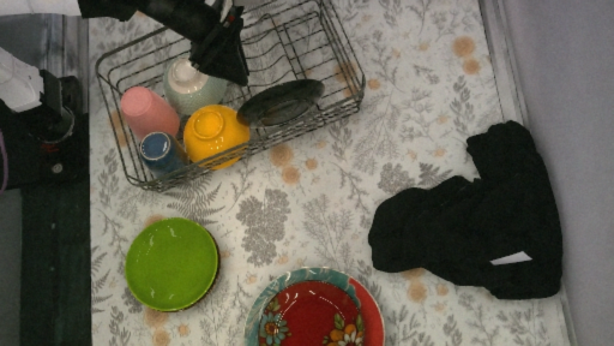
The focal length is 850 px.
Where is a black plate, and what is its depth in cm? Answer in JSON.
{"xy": [292, 97], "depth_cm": 131.4}
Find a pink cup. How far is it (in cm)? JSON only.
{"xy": [138, 101], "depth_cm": 134.5}
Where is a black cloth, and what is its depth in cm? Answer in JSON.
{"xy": [512, 219], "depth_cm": 123.7}
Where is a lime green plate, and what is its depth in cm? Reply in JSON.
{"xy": [161, 281], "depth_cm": 135.7}
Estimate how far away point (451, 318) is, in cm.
127.2
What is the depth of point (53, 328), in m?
1.376
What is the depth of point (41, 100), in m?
1.332
